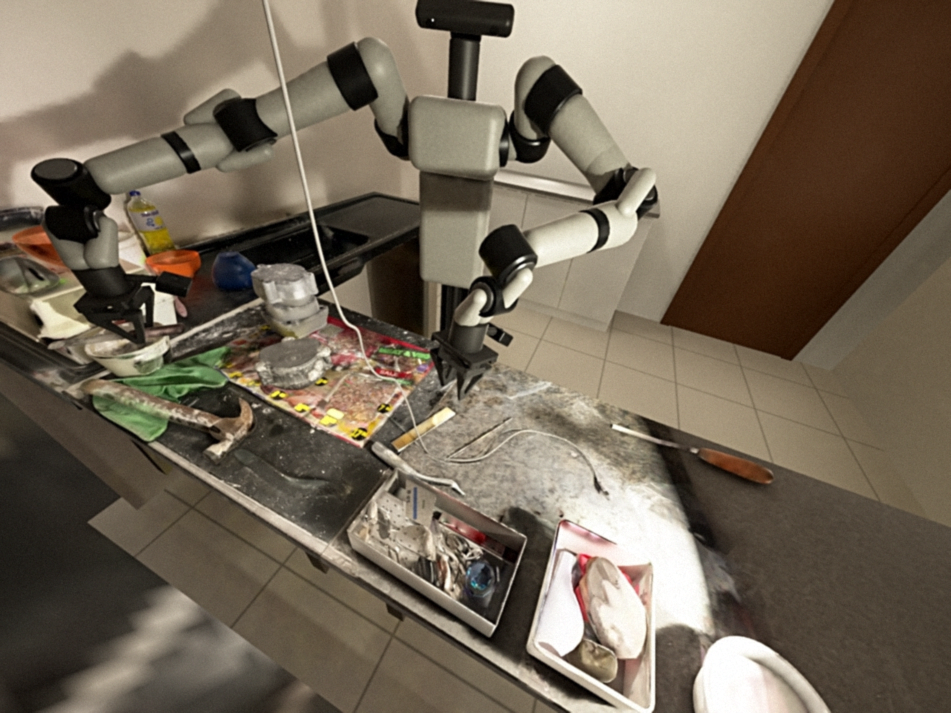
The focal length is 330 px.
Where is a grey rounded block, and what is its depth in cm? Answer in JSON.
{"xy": [302, 364], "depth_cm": 61.4}
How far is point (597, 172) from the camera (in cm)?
56.4
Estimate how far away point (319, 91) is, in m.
0.602
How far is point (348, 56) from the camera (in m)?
0.582
